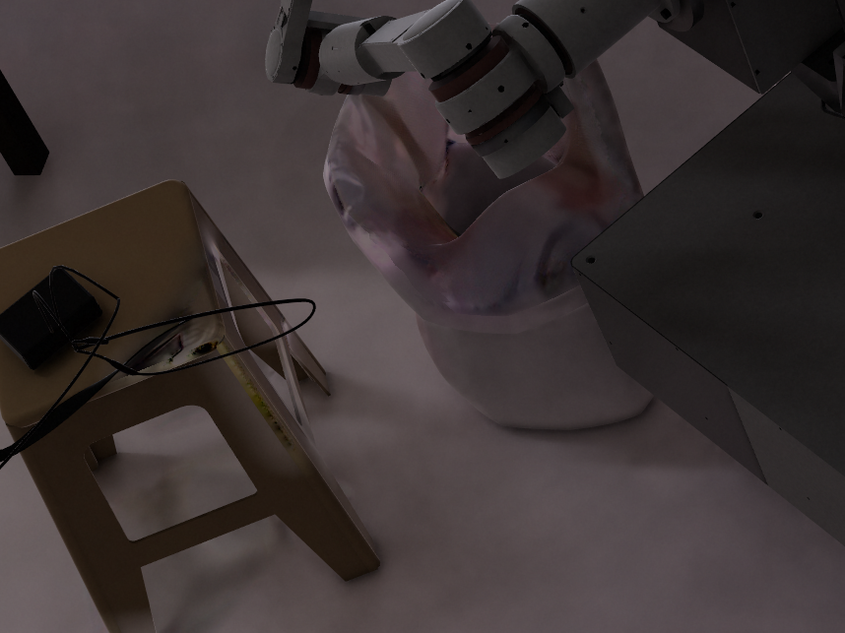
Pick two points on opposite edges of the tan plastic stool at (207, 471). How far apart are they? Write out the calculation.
Real size ~ 33.3 cm
Edge pixels: (50, 514), (315, 443)
Size in the image = sqrt((315 - 50)**2 + (514 - 443)**2) = 274 px
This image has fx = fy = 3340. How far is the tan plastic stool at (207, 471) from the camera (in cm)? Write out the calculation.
Distance from the camera = focal length * real size / size in the image = 3340 * 33.3 / 274 = 405.9 cm
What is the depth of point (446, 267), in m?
3.99
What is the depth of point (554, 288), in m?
3.94
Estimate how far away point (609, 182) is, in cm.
399.4
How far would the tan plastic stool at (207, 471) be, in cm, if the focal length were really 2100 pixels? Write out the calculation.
Distance from the camera = focal length * real size / size in the image = 2100 * 33.3 / 274 = 255.2 cm
